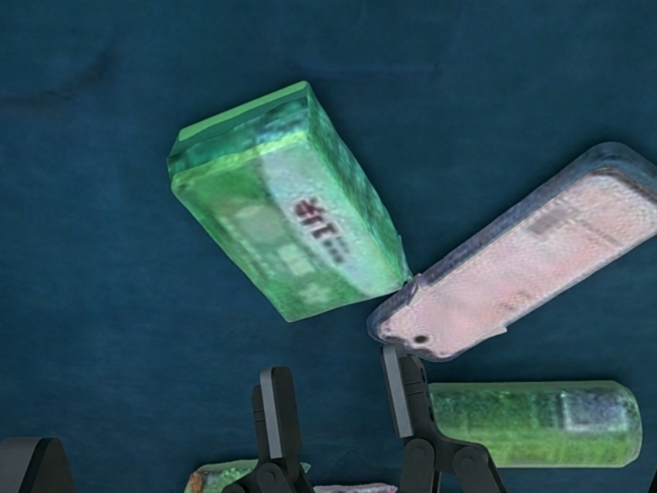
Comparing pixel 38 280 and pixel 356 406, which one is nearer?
pixel 38 280

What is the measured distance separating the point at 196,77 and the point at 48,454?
0.822 feet

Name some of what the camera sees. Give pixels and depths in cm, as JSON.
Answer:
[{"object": "green rectangular pack", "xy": [233, 185], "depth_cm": 32.5}, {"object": "phone case package", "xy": [447, 299], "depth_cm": 43.0}]

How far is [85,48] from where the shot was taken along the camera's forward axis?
31.8cm

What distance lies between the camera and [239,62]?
0.326 meters

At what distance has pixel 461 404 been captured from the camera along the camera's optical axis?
50.2cm

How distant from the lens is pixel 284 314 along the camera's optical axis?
1.305 ft

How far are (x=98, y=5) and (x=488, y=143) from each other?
184mm

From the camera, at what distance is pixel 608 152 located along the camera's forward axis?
0.352 m

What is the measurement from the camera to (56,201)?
38.7 centimetres

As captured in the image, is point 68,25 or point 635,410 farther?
point 635,410

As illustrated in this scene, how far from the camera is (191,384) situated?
527mm

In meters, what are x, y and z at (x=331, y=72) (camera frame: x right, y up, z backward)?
(0.001, 0.075, -0.331)

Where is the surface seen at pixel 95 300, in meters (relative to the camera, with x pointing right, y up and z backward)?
(-0.138, -0.032, -0.452)

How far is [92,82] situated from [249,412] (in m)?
0.302

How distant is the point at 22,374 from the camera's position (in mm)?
513

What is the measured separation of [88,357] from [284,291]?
185mm

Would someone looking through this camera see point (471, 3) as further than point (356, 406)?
No
